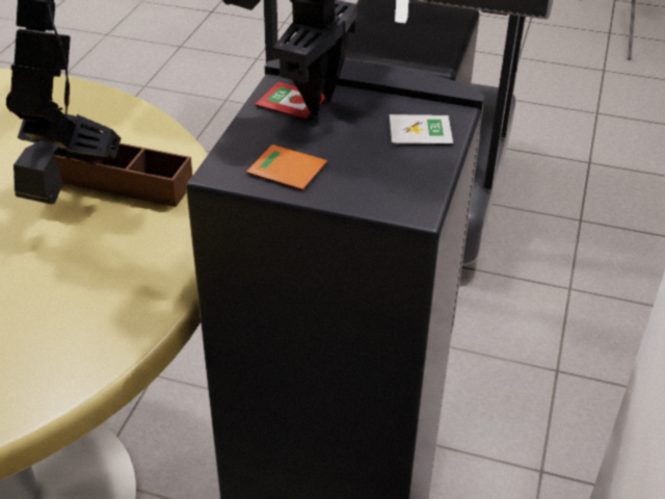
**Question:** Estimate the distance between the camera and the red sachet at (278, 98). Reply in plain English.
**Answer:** It's 1198 millimeters away.

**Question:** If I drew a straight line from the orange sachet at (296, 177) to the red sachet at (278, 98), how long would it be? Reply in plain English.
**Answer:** Straight line: 177 millimeters.

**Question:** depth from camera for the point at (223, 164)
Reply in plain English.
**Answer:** The depth is 1092 millimeters.

